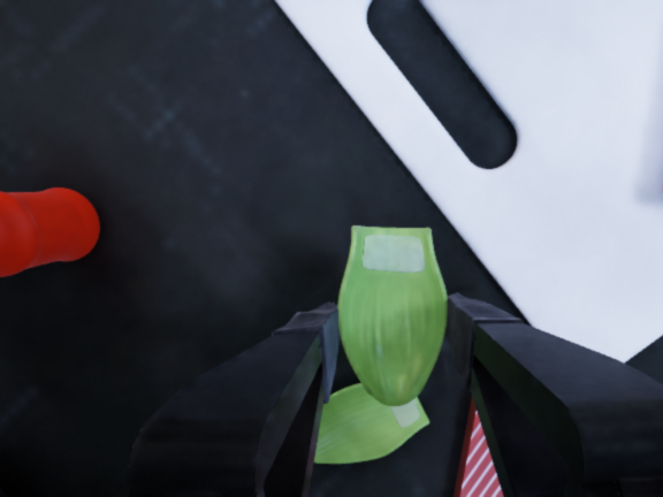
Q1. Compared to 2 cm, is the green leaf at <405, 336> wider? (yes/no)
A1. yes

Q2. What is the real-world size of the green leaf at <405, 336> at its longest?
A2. 5.6 cm

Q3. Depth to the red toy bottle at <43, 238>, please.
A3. 16.2 cm

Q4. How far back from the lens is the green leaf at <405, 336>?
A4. 15.0 cm

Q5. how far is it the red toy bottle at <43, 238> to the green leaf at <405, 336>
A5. 13.0 cm

